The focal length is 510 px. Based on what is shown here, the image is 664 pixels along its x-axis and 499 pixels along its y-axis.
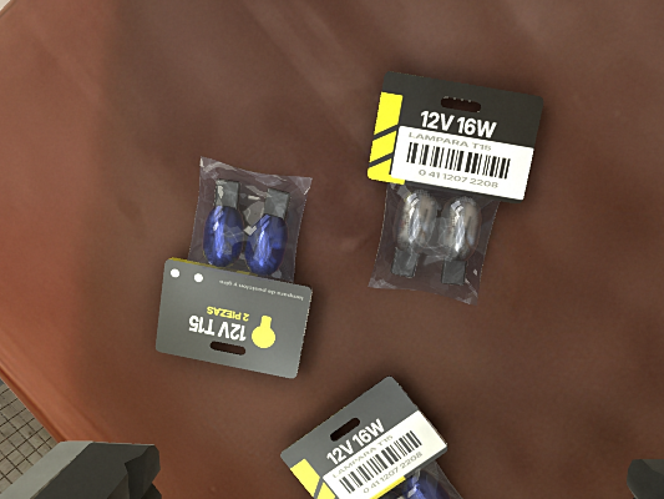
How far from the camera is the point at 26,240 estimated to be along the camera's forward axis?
0.214 m

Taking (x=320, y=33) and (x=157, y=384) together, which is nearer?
(x=320, y=33)

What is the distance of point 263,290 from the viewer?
19.8 centimetres

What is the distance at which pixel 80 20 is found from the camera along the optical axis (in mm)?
197

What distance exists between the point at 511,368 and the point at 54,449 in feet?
0.564

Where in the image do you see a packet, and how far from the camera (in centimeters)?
[452, 159], 18.4 centimeters

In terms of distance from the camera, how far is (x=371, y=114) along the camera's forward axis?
0.194m

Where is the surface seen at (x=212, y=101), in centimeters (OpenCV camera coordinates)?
(-4.6, -5.7, 19.8)

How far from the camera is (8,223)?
0.213 meters

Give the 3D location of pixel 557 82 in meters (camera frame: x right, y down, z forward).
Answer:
(0.084, -0.062, 0.186)

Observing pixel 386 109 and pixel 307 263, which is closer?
pixel 386 109

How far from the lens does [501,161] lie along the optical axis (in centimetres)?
18.3

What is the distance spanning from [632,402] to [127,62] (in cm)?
24.2

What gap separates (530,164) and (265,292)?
11.0cm

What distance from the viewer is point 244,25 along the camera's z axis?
192 mm

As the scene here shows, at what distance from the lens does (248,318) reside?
0.661ft

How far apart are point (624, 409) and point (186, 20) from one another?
23.2 centimetres
